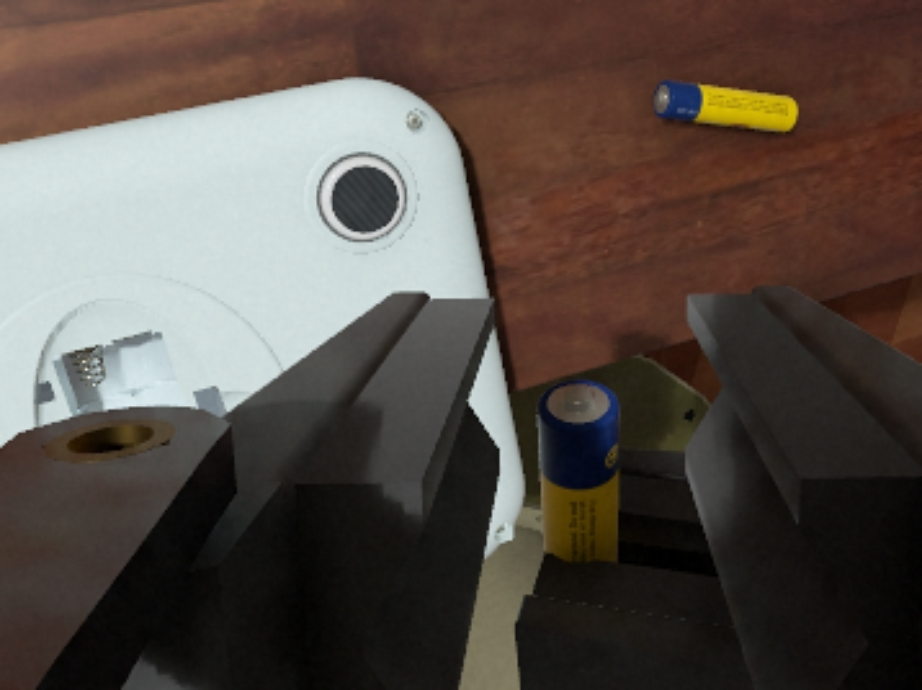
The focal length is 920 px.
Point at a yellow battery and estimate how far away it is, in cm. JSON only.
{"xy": [593, 462], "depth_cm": 11.3}
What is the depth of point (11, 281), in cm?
19.1
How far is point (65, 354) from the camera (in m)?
0.20
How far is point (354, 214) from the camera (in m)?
0.21
